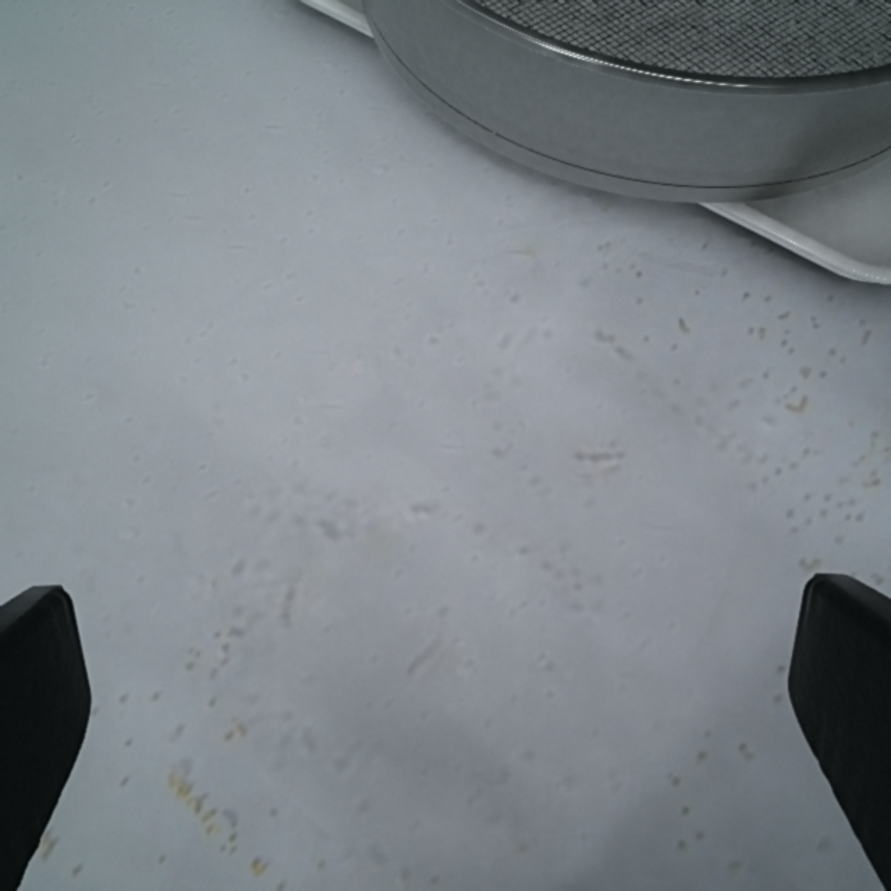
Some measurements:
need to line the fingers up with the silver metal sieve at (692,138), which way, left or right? Right.
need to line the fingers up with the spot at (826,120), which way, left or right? Right.
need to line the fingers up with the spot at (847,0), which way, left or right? Right.
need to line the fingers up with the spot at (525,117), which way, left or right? Right.
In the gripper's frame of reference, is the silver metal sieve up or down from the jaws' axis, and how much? Up: 58 millimeters.
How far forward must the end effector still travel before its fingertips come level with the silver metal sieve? 131 millimeters.
